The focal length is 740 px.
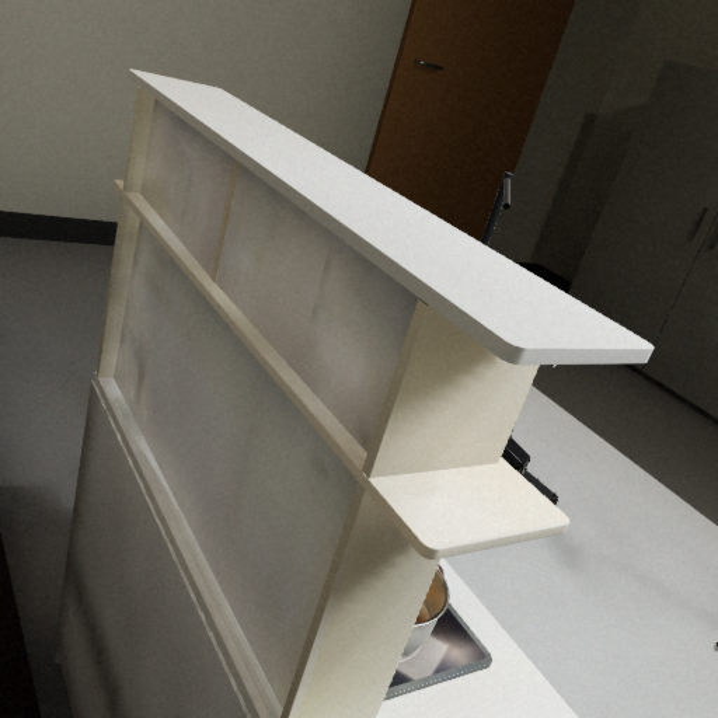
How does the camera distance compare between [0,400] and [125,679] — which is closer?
[125,679]

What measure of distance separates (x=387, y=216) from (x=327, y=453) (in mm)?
183

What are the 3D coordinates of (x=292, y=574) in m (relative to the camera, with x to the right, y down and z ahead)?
(-0.054, 0.175, 0.597)

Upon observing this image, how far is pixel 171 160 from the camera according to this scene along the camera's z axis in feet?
2.68

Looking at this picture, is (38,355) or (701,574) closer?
(701,574)

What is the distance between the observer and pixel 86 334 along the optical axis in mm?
2295

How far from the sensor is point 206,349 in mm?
744

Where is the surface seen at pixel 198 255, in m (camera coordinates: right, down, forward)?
(-0.163, -0.105, 0.747)

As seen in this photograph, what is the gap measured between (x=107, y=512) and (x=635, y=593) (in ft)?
2.52

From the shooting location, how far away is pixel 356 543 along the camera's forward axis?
19.68 inches

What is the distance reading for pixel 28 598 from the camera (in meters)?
1.34

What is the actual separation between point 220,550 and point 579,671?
0.50m

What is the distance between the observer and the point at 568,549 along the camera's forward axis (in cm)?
115.7

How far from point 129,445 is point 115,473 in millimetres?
60

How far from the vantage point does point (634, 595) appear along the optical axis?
1.09 meters

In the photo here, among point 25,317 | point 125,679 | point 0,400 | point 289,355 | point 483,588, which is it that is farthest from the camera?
point 25,317

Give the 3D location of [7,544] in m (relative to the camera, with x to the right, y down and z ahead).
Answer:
(-0.686, 0.363, 1.437)

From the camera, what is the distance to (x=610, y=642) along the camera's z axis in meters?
0.98

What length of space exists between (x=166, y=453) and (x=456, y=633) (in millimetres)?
376

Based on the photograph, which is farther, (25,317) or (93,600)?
(25,317)

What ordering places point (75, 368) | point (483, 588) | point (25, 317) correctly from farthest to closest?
point (25, 317) → point (75, 368) → point (483, 588)

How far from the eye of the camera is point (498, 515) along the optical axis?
47.5 cm

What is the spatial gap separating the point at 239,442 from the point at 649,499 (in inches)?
38.40
